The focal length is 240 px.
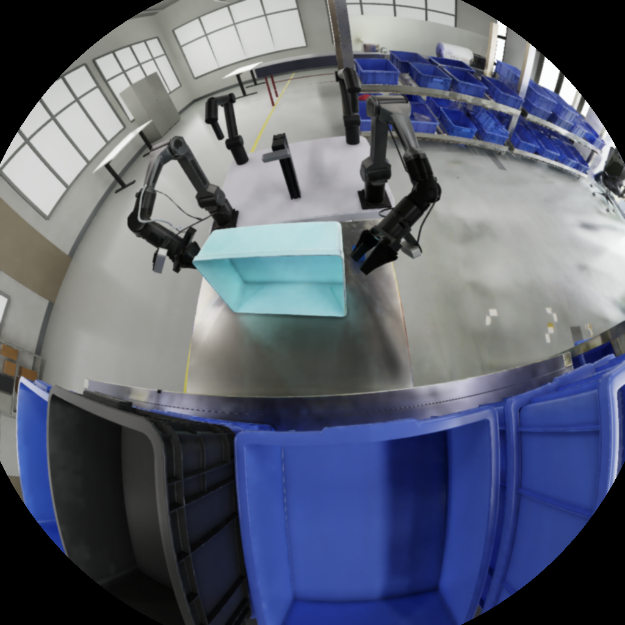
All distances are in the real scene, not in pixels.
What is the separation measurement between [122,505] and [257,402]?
387mm

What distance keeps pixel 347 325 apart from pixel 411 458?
14.07 inches

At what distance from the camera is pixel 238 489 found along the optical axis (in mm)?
250

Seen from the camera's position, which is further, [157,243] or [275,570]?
[157,243]

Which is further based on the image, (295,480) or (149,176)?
(149,176)

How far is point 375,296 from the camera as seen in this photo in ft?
2.06

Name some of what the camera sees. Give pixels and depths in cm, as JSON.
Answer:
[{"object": "light turquoise bin", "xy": [259, 269], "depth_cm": 64.4}]

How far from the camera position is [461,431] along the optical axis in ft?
1.01

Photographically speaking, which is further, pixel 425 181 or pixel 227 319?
pixel 227 319

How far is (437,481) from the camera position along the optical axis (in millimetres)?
334

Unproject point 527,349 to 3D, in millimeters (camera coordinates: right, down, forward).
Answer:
(1483, 255, 1158)

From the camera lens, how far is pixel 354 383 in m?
0.55

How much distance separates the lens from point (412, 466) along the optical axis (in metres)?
0.36

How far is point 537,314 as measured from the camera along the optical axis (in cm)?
122.3

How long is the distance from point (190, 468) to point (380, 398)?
1.166 ft

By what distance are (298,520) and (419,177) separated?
74.6 centimetres

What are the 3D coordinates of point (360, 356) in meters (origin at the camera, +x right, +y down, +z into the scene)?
(0.118, 0.108, 0.574)

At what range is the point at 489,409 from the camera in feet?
0.78
